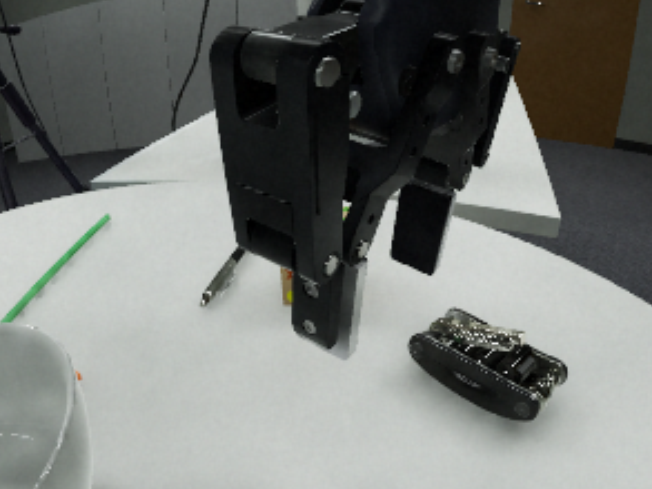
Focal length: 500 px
Tell me the distance from the viewpoint to point (265, 381).
0.284 m
Does point (370, 358) lie beyond 0.5 m of the camera?
No
Looking at this photo, what's the depth of point (406, 101)?
0.122 m
Point (557, 274) is how far from the camera?
0.380 m
What distance is there between point (290, 76) and point (406, 101)?
0.045 m
